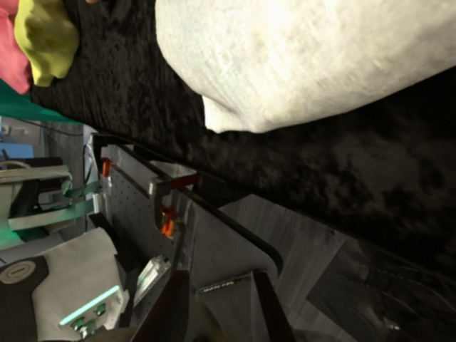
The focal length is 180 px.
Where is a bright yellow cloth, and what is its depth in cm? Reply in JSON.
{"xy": [40, 35], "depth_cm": 22.1}
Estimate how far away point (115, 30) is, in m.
0.19
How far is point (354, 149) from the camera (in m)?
0.08
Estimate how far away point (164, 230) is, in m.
0.28
